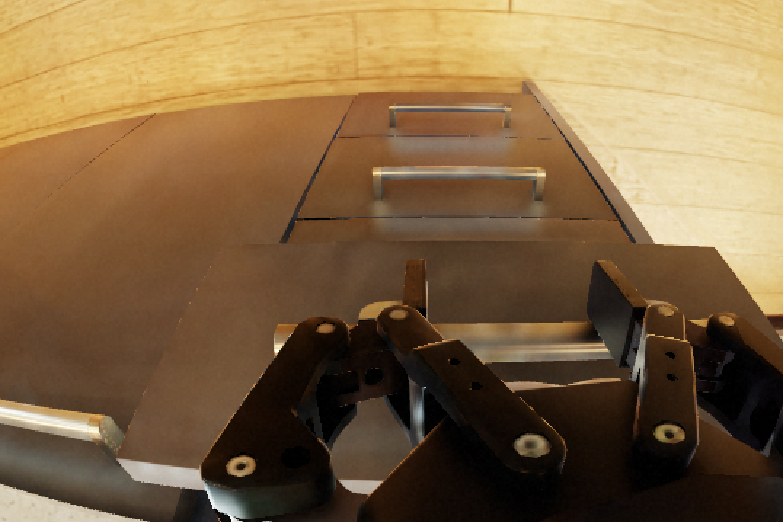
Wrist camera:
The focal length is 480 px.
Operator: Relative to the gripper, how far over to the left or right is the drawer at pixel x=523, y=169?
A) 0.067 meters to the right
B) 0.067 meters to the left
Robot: A
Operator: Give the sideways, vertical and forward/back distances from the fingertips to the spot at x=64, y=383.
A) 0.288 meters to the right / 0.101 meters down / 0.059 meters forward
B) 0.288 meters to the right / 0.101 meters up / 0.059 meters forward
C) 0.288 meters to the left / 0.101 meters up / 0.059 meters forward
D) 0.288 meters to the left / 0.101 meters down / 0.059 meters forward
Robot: D
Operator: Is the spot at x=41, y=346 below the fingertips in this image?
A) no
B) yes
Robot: B
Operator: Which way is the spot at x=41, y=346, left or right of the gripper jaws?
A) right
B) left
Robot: B
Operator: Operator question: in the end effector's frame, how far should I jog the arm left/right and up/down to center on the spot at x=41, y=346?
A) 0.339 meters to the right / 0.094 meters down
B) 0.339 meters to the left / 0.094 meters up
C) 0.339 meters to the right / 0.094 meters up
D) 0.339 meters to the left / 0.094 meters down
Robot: D
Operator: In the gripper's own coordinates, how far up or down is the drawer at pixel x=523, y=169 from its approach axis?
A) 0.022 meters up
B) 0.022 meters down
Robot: B
